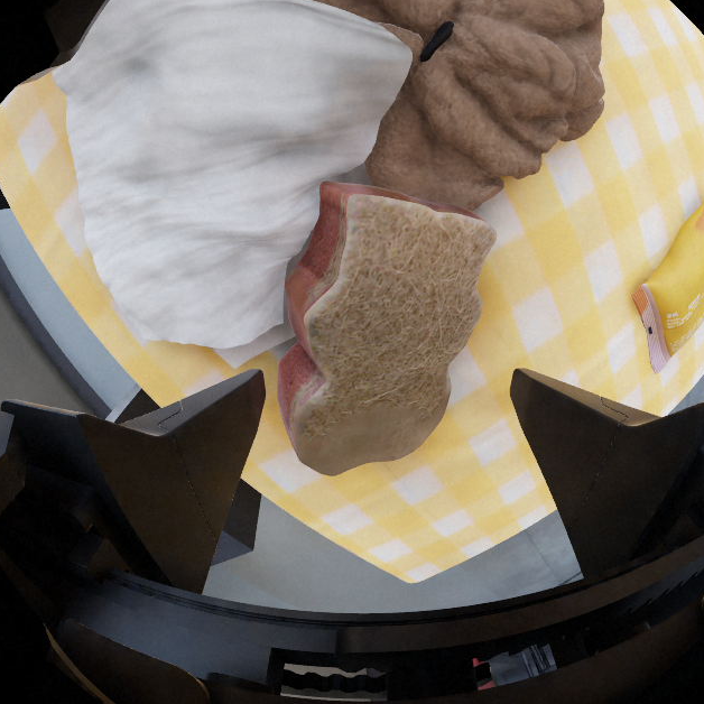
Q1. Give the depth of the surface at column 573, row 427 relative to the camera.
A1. Its depth is about 0.073 metres.

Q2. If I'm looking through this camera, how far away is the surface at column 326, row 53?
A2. It's roughly 0.057 metres from the lens.

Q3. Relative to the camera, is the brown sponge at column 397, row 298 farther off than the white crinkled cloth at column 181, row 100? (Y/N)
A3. Y.

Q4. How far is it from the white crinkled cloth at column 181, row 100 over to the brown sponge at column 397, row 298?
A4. approx 0.091 metres

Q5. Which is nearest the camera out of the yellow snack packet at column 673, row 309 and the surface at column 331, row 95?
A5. The nearer one is the surface at column 331, row 95.

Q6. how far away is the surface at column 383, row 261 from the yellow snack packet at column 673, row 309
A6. Approximately 0.198 metres.

